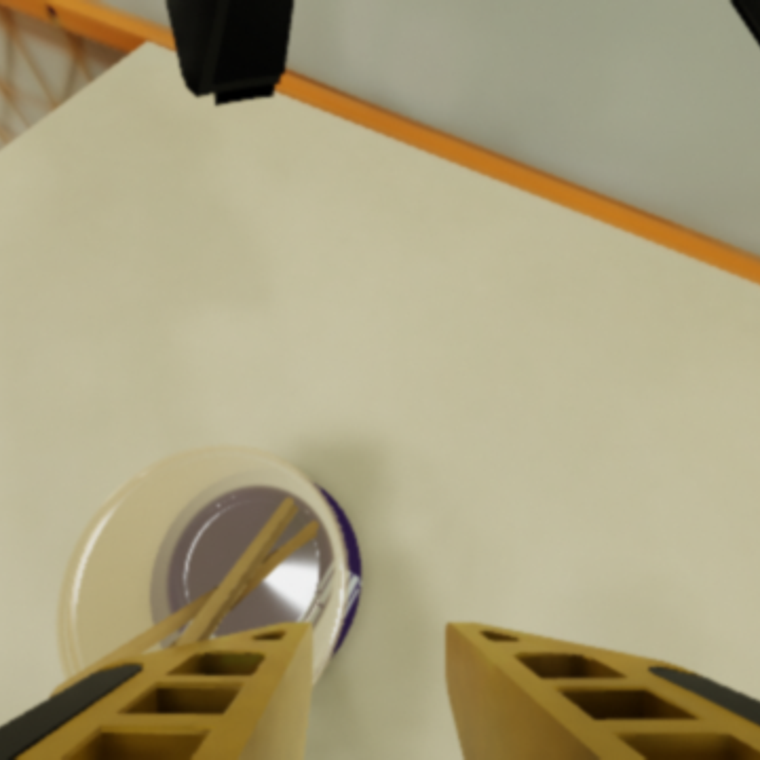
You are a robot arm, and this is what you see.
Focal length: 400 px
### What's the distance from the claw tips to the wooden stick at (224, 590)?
4.1 inches.

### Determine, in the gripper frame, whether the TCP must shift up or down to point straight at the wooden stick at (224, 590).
Down.

